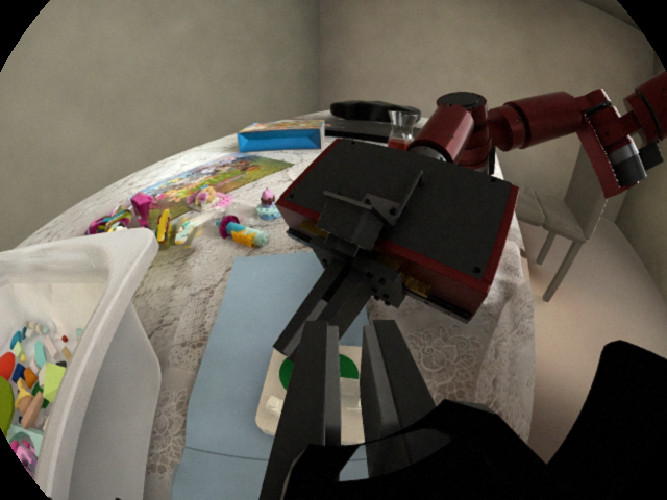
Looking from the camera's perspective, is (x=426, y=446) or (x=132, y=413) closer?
(x=426, y=446)

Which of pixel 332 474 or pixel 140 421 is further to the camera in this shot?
pixel 140 421

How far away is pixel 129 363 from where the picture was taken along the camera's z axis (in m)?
0.104

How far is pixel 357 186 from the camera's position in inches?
6.62

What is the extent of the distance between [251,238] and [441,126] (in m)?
0.212

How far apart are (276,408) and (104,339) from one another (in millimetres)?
92

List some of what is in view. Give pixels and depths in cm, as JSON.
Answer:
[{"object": "cardboard box", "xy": [269, 130], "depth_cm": 58.6}]

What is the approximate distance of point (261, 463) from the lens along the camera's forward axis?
0.359ft

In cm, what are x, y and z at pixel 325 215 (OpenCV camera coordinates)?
(-0.4, -1.7, 12.4)

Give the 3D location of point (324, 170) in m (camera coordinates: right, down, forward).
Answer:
(-0.007, -0.059, 0.187)

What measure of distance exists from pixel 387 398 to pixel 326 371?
15 millimetres

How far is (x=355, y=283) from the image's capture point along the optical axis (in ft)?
0.456

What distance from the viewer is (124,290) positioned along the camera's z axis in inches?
3.81

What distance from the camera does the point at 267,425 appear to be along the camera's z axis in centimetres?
11.8

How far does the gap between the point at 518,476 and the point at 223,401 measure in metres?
0.169

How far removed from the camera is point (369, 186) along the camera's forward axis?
0.543 ft

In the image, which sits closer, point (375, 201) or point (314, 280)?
point (375, 201)

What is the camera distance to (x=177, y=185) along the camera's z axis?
1.450 ft
